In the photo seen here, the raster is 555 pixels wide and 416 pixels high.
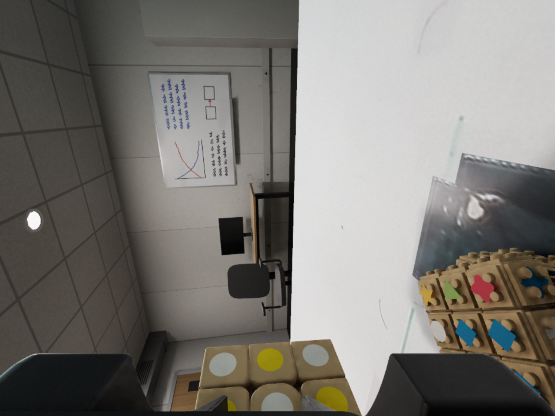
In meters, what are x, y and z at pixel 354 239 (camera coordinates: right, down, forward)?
(0.117, 0.049, 0.399)

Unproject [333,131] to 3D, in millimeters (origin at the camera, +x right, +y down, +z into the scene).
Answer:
(98, -134, 453)

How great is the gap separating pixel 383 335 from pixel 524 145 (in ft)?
0.864

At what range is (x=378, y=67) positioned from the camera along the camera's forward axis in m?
0.309

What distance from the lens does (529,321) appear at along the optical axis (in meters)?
0.107

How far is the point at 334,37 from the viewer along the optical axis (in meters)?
0.428

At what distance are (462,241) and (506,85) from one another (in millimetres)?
112

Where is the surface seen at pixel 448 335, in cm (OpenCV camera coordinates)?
(9.3, 7.0, 14.4)

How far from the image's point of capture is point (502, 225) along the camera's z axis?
0.177 metres

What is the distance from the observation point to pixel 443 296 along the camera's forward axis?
5.85 inches

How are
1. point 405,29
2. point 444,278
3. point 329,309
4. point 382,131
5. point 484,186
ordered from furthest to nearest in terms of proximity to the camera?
point 329,309 > point 382,131 > point 405,29 > point 484,186 > point 444,278

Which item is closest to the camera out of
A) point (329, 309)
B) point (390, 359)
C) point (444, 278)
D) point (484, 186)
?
point (390, 359)

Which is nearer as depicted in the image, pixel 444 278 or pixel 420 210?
pixel 444 278

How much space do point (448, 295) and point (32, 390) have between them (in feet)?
0.543

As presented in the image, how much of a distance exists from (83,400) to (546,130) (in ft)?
0.739

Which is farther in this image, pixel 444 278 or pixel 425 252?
pixel 425 252

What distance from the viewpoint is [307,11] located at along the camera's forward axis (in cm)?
55.9

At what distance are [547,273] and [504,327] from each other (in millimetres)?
29

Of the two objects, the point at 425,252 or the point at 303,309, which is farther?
the point at 303,309

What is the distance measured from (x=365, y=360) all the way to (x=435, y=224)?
0.855 ft

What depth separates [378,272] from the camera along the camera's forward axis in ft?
1.101

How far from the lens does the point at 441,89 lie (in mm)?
220

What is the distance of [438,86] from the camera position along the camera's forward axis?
22.3 cm
